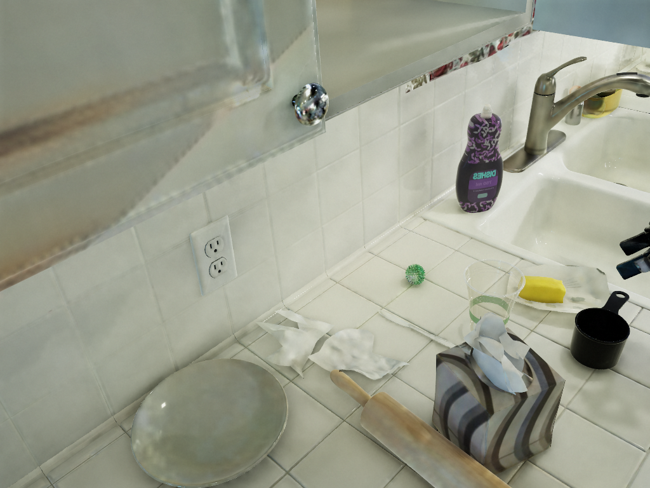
Measured in 3D, the distance from the crumpled white napkin near (342,351) to pixel (177,440) is 28.2 centimetres.
The real-world distance between the wooden rolling pin near (400,436) and pixel (614,103) is approximately 128.6 centimetres.
The camera is separated from the dish soap bottle near (484,162) by 119.1 centimetres.
